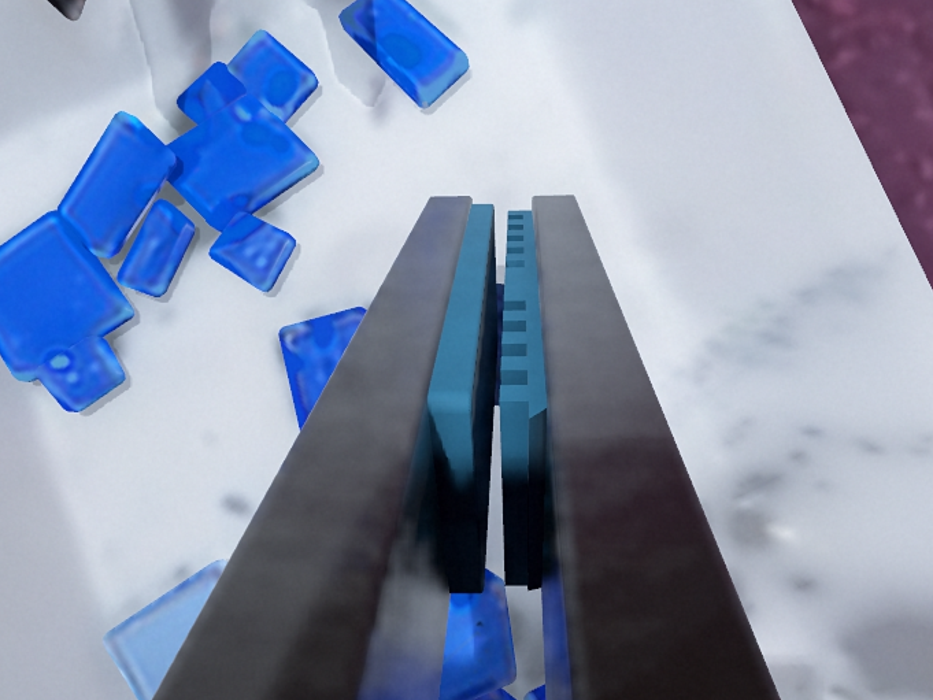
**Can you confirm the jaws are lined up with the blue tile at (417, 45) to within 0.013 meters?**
no

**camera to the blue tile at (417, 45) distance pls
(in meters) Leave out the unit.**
0.091

